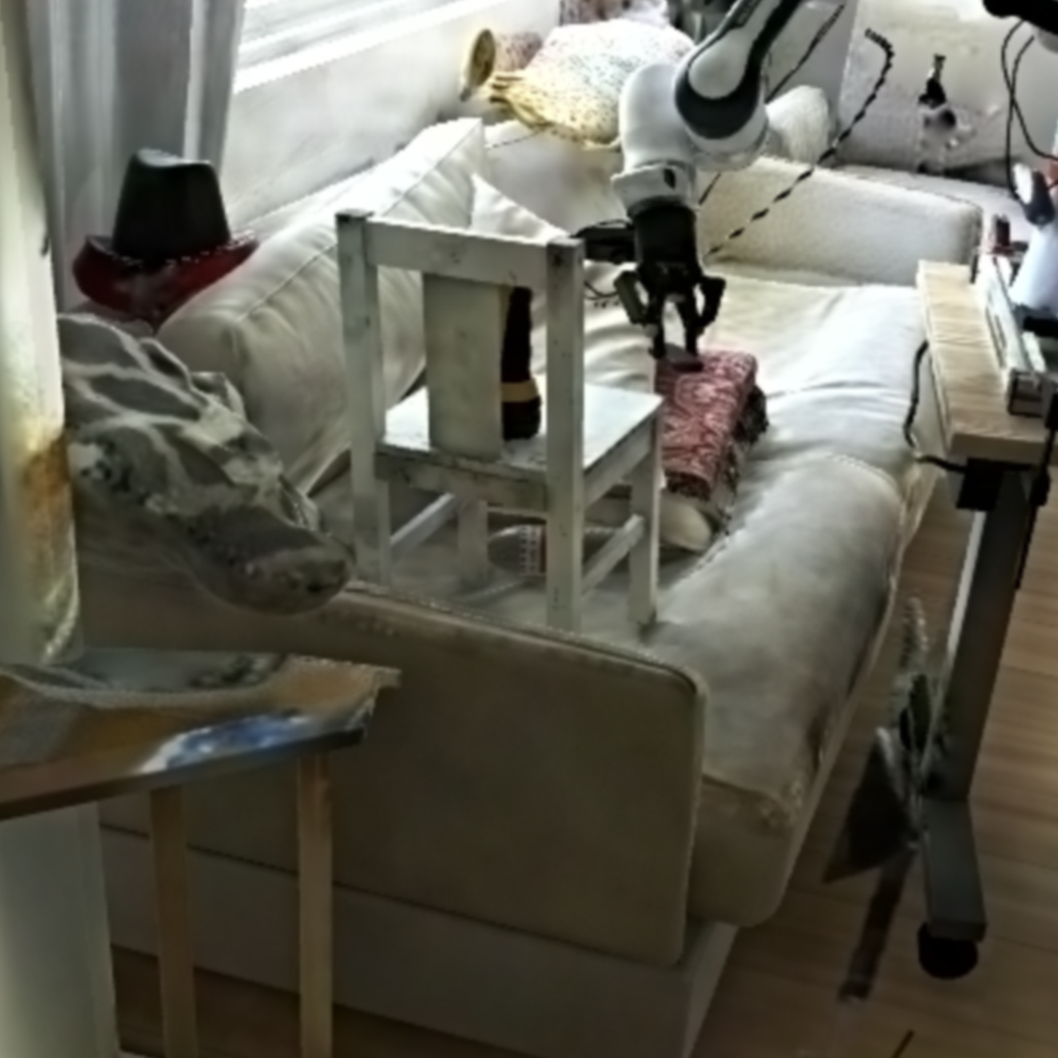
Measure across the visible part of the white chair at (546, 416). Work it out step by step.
Physical span: about 36.7 cm
Edge pixels: (351, 428), (663, 409)
Span in pixels = sqrt((663 - 351)^2 + (428 - 409)^2) = 313 px
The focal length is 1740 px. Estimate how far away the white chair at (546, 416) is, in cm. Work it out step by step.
Distance = focal length * physical span / span in pixels = 1740 * 36.7 / 313 = 204.0 cm
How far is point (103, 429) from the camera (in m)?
1.62
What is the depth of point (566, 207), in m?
2.94
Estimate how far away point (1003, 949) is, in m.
2.31
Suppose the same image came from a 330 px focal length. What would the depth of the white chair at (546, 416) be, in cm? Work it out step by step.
Distance = focal length * physical span / span in pixels = 330 * 36.7 / 313 = 38.7 cm
